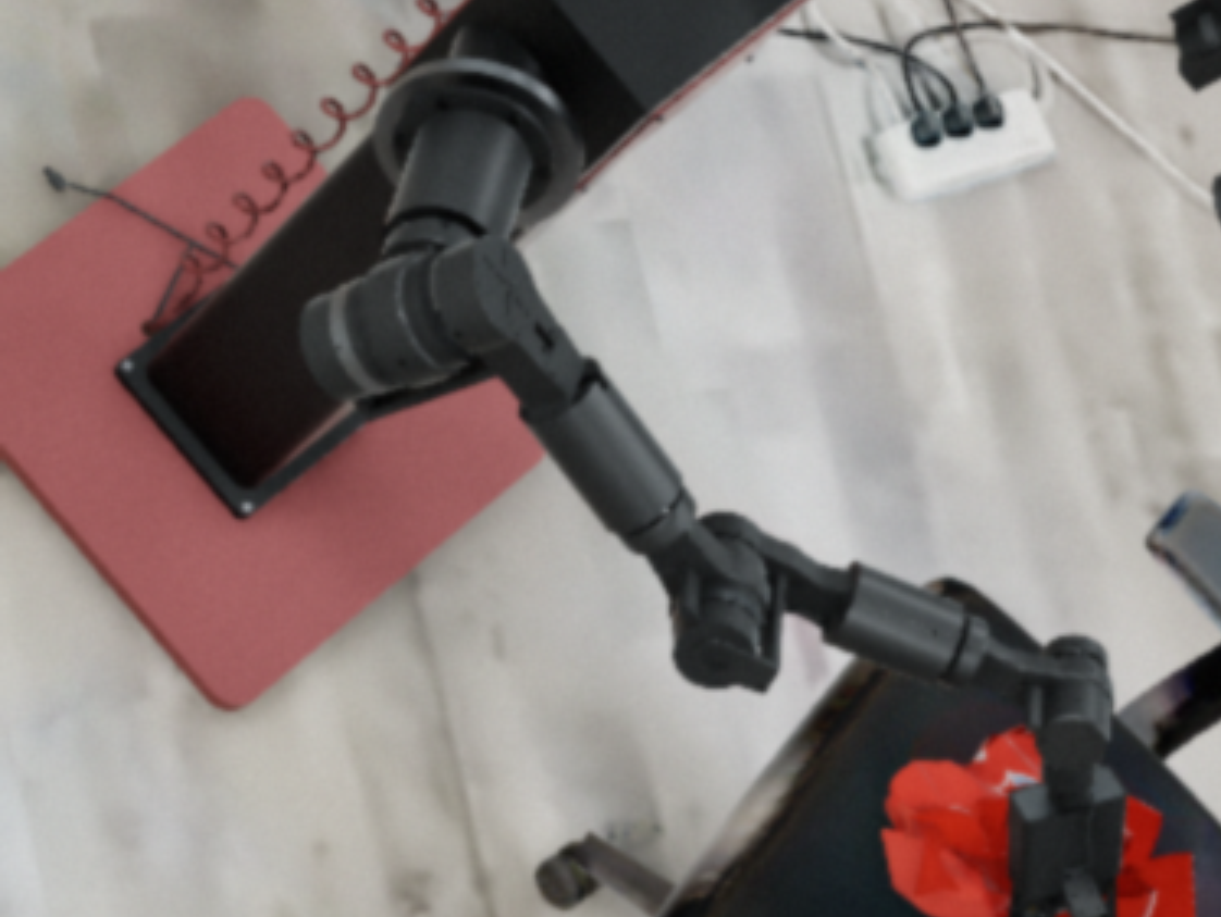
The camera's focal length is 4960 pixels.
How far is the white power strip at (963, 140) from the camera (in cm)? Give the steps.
Real span ≈ 8.8 cm
Edge pixels: (953, 104), (976, 182)
Span in the image = √((976 − 953)² + (182 − 104)²) = 81 px
Distance = focal length × real span ÷ span in the image = 4960 × 8.8 ÷ 81 = 538.9 cm
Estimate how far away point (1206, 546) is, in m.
4.45
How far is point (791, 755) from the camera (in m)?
4.45
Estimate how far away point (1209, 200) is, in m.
5.53
